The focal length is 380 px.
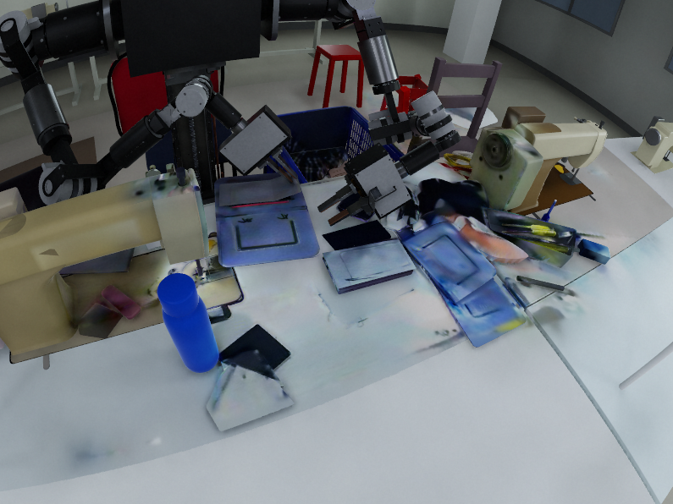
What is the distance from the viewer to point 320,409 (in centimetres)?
55.4

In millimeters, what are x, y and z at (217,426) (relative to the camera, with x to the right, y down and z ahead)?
(-177, 260, 512)

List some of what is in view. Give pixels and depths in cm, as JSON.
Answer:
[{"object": "black cloth scraps", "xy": [251, 336], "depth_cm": 62.4}, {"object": "blue templates", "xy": [463, 264], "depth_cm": 78.5}, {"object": "blue template", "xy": [496, 314], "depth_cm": 71.5}]

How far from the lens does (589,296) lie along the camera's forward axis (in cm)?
78.7

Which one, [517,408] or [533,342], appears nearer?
[517,408]

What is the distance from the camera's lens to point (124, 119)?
1487mm

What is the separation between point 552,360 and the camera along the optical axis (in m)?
0.656

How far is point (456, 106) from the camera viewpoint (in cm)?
160.3

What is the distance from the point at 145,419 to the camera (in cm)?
49.7

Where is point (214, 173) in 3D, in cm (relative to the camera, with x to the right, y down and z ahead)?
(-45.1, -29.2, 135.6)

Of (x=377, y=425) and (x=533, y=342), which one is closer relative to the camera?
(x=377, y=425)

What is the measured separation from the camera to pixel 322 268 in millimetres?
751

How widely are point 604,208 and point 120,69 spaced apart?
6.327 ft

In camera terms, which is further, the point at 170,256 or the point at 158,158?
the point at 158,158

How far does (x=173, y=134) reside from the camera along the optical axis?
116.6 cm

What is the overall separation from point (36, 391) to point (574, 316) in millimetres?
1076

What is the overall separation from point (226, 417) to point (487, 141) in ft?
2.673

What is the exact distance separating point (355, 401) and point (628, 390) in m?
0.598
